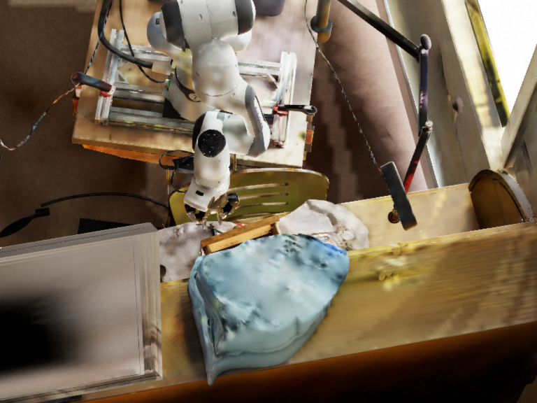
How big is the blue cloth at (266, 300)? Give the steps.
Actual span: about 35.7 cm
Edges: (195, 324), (346, 274)
Apparent span = sqrt((346 - 195)^2 + (324 - 274)^2) = 159 px
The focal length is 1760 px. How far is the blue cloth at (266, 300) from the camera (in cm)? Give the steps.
Depth = focal length * actual span / apparent span = 1760 * 35.7 / 159 = 395.2 cm
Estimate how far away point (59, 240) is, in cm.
308.4
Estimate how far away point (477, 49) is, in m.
4.721
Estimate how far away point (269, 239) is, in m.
3.983
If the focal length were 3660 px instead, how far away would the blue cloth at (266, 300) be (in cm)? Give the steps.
Depth = focal length * actual span / apparent span = 3660 * 35.7 / 159 = 821.8 cm
